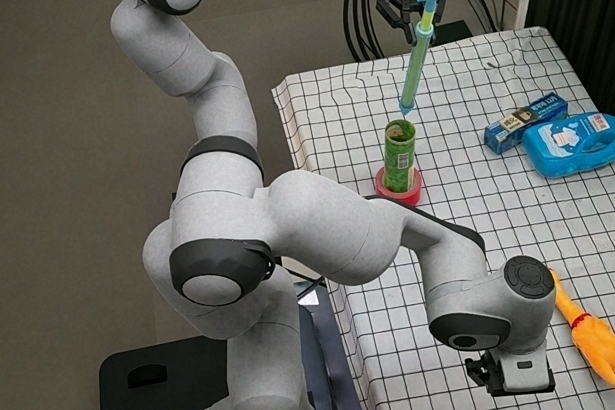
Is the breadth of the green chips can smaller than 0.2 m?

yes

